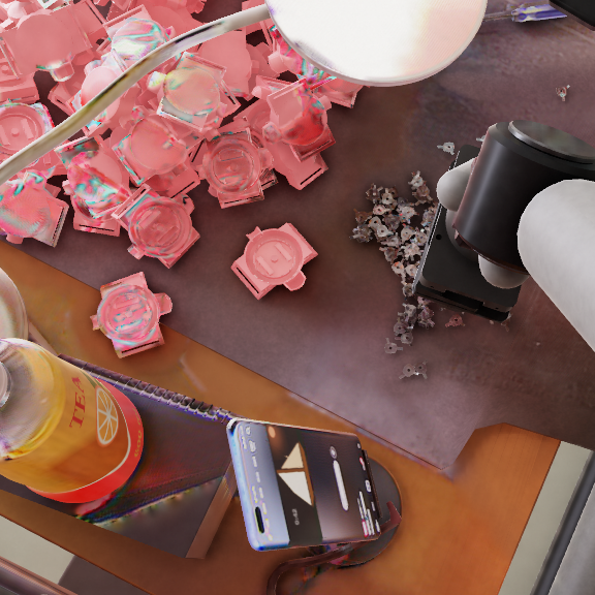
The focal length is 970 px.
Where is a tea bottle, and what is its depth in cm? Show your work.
Location: (74, 449)
Edge pixels: (10, 479), (68, 362)
Span in the image = √((68 - 10)² + (479 - 362)²) = 131 px
Physical span ≈ 6.9 cm
Distance from the camera = focal length × physical span / span in the image = 970 × 6.9 / 131 = 51.1 cm
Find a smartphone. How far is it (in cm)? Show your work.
Location: (296, 475)
Edge pixels: (293, 425), (316, 545)
Span in the image = √((316 - 293)² + (545 - 425)²) = 122 px
Physical span ≈ 7.3 cm
Distance from the camera = focal length × physical span / span in the image = 970 × 7.3 / 122 = 58.0 cm
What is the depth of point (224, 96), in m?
0.73
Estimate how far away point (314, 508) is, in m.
0.58
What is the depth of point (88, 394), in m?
0.54
